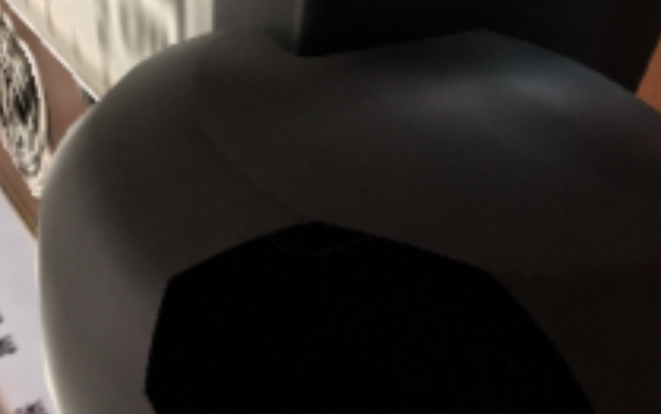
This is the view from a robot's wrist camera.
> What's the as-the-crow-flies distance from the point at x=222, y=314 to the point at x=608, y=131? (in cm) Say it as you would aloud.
two centimetres
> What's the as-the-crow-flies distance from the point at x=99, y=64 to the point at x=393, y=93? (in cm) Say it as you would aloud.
three centimetres
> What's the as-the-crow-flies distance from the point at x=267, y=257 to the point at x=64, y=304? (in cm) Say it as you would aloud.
two centimetres
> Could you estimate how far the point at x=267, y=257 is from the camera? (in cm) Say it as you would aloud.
four centimetres
